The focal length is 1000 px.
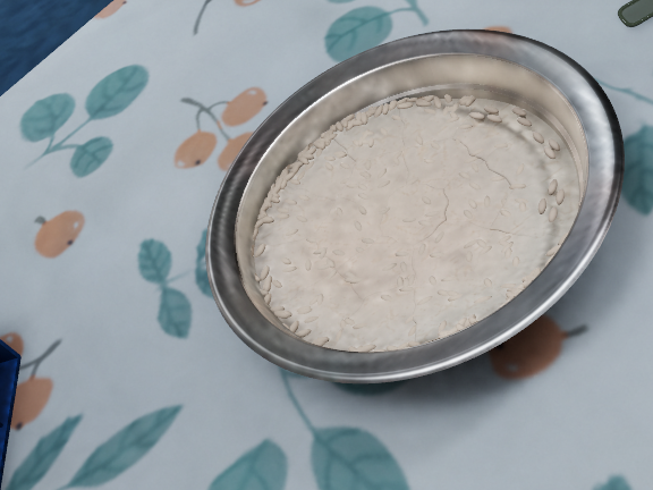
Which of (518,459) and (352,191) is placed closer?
(518,459)

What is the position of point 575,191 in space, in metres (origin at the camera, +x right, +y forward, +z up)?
(0.075, 0.307, 0.016)

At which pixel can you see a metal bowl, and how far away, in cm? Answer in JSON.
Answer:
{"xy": [502, 69], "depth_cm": 33.4}

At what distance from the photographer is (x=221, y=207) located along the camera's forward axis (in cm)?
34.2

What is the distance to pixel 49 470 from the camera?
1.169 feet

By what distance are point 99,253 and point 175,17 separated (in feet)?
0.46

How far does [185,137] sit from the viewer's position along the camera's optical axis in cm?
43.2

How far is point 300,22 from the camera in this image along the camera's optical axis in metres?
0.45

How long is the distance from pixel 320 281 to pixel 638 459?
109 mm

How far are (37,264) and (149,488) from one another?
0.13 metres

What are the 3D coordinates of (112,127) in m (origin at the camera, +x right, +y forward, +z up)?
(-0.098, 0.457, 0.054)

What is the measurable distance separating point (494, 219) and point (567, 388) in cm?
5.5

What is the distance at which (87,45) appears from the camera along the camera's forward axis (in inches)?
19.80

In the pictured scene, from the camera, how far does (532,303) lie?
272 millimetres

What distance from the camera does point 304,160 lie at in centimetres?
35.5

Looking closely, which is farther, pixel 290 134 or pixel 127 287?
pixel 127 287

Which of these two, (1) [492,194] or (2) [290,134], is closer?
(1) [492,194]

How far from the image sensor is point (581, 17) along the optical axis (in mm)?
381
